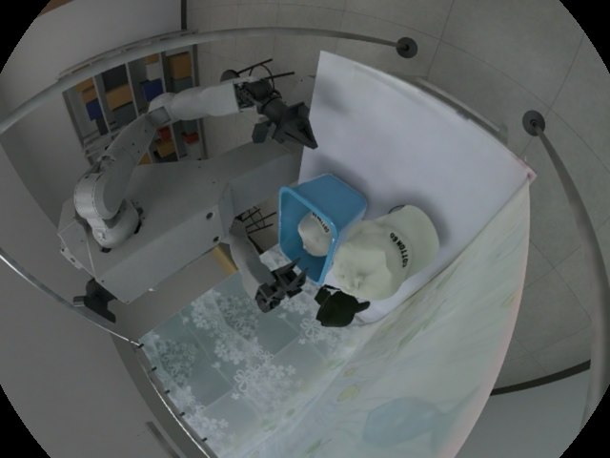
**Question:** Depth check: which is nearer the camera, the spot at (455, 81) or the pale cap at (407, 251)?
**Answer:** the pale cap at (407, 251)

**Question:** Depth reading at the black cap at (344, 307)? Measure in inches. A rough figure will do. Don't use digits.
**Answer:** thirty inches

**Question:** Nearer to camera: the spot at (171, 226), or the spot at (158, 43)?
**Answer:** the spot at (158, 43)

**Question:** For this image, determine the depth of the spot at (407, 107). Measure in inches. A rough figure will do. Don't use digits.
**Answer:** eighteen inches

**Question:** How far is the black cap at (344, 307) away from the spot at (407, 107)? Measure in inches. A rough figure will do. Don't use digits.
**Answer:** twenty-five inches

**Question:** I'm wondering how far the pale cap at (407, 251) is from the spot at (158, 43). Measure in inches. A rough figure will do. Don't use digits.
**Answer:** twenty-seven inches

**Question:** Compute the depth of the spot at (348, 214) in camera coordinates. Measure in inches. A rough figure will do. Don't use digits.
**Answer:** twenty-five inches

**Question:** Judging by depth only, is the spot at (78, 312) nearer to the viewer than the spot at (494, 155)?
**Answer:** no

